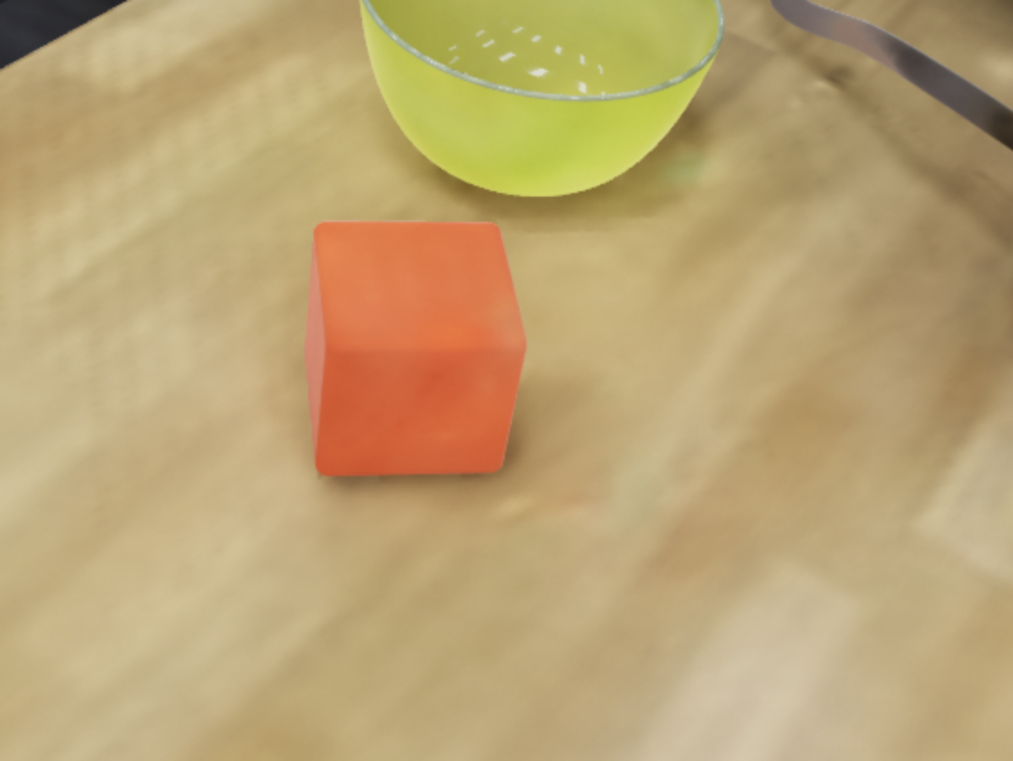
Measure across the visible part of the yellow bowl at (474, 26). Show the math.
True size ≈ 11.6 cm
Edge pixels: (368, 48), (718, 48)
Size in pixels = 718 - 368 = 350 px
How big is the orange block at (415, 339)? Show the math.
True size ≈ 6.8 cm
Edge pixels: (415, 222), (415, 474)
Size in pixels = 474 - 222 = 252 px
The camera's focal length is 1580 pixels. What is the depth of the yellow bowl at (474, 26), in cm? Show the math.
Depth = focal length · true size / size in pixels = 1580 · 11.6 / 350 = 52.4 cm
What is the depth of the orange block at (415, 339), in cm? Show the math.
Depth = focal length · true size / size in pixels = 1580 · 6.8 / 252 = 42.6 cm
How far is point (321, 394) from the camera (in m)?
0.408
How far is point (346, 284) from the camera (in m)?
0.409
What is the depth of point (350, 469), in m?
0.425
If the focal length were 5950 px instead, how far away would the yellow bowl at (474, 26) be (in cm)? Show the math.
Depth = focal length · true size / size in pixels = 5950 · 11.6 / 350 = 197.2 cm
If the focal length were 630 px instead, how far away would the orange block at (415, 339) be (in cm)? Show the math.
Depth = focal length · true size / size in pixels = 630 · 6.8 / 252 = 17.0 cm
